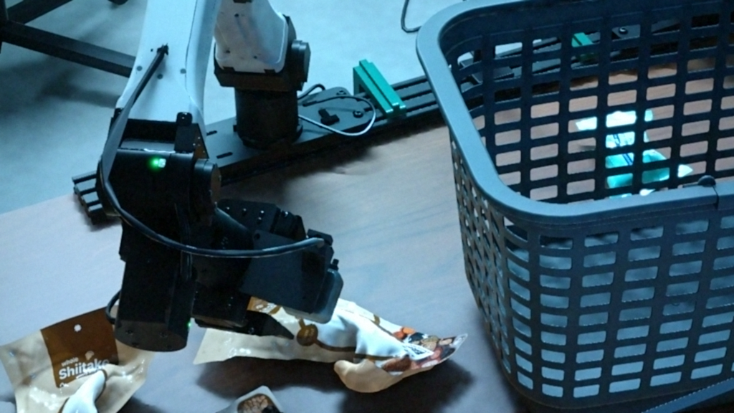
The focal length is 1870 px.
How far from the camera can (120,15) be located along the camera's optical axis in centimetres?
344.4

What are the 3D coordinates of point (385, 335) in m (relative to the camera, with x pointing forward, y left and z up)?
(1.628, -0.016, -0.112)

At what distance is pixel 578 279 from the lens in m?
1.462

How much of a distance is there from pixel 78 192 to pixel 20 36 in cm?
140.2

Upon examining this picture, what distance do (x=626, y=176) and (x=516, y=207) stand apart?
0.450 metres

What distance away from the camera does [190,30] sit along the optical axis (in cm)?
141.3

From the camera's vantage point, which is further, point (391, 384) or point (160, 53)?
point (391, 384)

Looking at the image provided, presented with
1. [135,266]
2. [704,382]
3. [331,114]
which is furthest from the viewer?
[331,114]

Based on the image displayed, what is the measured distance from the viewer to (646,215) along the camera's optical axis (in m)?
1.426

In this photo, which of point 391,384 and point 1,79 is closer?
point 391,384

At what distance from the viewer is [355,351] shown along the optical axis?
1.645 m

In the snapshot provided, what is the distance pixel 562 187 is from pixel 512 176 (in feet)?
0.490

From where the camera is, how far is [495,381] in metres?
1.653

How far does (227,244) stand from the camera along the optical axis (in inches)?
58.01

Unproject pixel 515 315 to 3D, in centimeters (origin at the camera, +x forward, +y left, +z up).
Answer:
(152.1, -12.0, -8.8)

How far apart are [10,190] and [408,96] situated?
4.158 ft

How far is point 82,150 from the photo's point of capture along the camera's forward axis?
3132mm

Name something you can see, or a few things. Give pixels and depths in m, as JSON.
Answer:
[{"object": "grey plastic basket", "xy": [659, 294], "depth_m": 1.492}]
